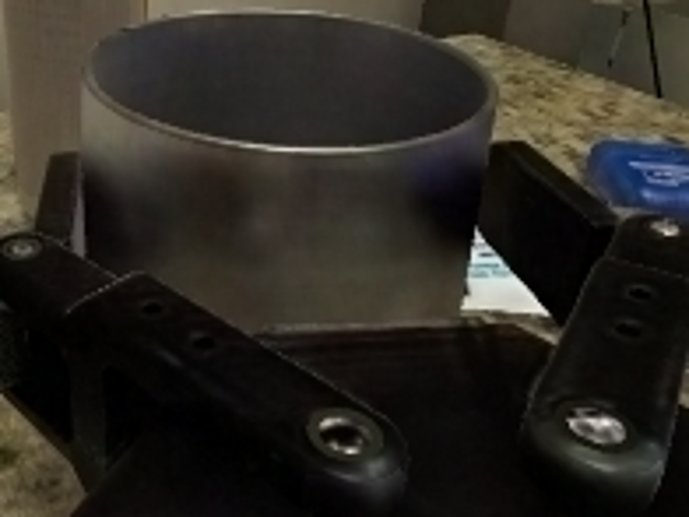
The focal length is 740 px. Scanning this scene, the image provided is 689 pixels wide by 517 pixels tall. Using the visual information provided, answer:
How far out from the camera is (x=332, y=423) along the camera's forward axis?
7.8 centimetres

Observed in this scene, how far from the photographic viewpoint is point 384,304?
0.439 ft

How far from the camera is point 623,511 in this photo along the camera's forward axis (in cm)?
8.2

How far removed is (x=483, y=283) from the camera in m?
0.282

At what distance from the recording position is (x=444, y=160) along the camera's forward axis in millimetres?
126

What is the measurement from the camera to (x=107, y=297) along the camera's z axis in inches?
3.56

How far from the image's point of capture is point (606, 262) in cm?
11.3

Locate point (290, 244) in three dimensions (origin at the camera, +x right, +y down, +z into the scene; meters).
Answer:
(-0.010, -0.003, 0.121)

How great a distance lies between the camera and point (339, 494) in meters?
0.074

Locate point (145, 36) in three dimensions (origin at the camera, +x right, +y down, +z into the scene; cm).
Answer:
(-4.6, -5.1, 16.0)

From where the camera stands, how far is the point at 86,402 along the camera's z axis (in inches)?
3.77
